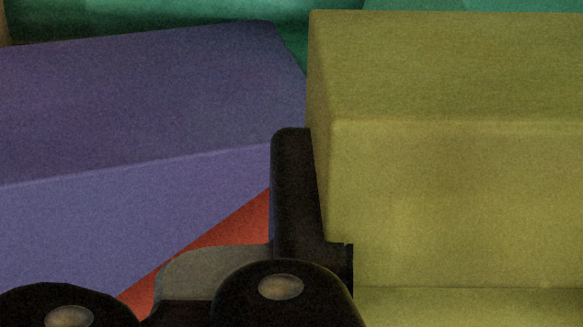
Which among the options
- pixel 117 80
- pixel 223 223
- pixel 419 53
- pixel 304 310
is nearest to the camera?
pixel 304 310

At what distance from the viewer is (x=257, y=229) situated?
317 mm

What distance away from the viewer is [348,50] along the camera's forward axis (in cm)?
14.9

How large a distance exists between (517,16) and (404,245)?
1.60 inches

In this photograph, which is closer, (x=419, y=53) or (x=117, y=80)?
(x=419, y=53)

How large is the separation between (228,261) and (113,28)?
0.565 ft

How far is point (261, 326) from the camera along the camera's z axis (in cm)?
11.3

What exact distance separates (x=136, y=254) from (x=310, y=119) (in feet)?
0.435

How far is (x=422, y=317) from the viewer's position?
0.157m

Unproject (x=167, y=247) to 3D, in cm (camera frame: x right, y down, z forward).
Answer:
(-2.6, 1.8, 28.7)

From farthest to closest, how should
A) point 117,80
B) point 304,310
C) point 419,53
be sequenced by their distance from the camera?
1. point 117,80
2. point 419,53
3. point 304,310

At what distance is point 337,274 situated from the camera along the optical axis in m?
0.129

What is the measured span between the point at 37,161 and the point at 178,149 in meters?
0.029

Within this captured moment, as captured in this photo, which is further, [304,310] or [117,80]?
[117,80]

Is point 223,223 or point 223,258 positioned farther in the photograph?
point 223,223

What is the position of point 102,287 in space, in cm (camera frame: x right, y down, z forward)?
(-4.0, 2.6, 28.8)

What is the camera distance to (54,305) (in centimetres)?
11.5

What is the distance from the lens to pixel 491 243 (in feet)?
0.441

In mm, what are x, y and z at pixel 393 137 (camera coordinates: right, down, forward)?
(10, -2, 130)

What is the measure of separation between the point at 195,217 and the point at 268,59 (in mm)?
38

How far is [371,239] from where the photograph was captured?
134 millimetres

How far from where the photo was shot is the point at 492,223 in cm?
13.4
